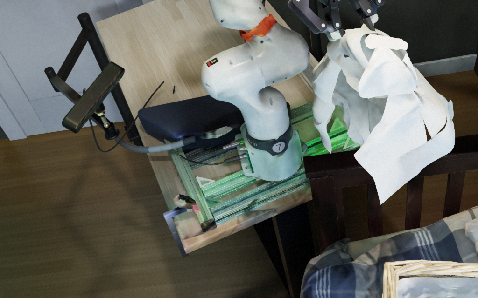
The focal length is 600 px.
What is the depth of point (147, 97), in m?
1.961
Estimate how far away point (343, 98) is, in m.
1.005
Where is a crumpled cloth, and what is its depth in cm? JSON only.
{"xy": [378, 80], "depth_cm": 77.4}
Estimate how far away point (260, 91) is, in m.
1.418
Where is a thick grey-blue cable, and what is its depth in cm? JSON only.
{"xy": [185, 142], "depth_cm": 166.1}
